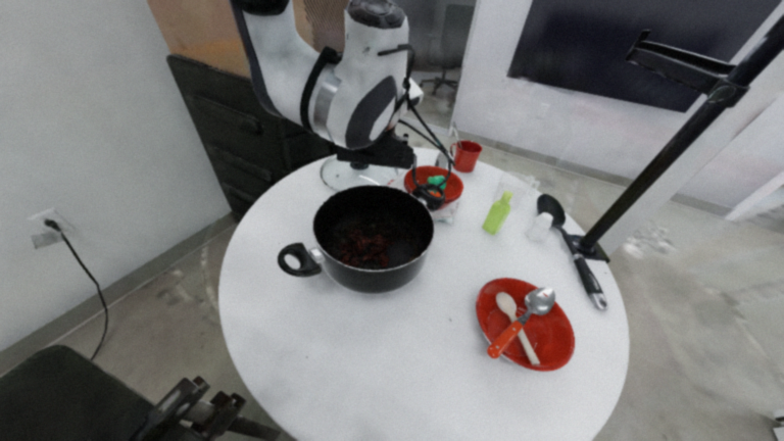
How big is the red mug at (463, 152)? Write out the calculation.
Actual size ≈ 11.5 cm
Edges: (457, 171), (468, 141)
Size in pixels = √((468 − 457)² + (171 − 141)²) = 32 px
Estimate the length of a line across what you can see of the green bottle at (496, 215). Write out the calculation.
Actual size ≈ 12.1 cm
Edges: (489, 232), (509, 190)
Size in pixels = √((509 − 489)² + (232 − 190)²) = 47 px
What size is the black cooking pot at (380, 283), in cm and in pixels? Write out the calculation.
Actual size ≈ 25.9 cm
Edges: (313, 217), (429, 248)
Size in pixels = √((429 − 313)² + (248 − 217)²) = 120 px
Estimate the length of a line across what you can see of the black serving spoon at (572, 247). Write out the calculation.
Actual size ≈ 33.0 cm
Edges: (541, 195), (608, 306)
Size in pixels = √((608 − 541)² + (306 − 195)²) = 130 px
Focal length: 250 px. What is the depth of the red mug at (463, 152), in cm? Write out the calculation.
Depth = focal length × actual size ÷ size in pixels = 250 × 11.5 ÷ 32 = 89.8 cm
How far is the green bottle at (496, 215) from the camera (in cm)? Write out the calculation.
Depth = focal length × actual size ÷ size in pixels = 250 × 12.1 ÷ 47 = 64.4 cm
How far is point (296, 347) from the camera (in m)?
0.425
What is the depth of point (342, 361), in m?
0.414
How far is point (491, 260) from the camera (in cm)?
59.2
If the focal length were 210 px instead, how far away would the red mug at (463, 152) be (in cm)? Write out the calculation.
Depth = focal length × actual size ÷ size in pixels = 210 × 11.5 ÷ 32 = 75.5 cm
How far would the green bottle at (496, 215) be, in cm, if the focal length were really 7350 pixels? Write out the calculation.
Depth = focal length × actual size ÷ size in pixels = 7350 × 12.1 ÷ 47 = 1892.2 cm
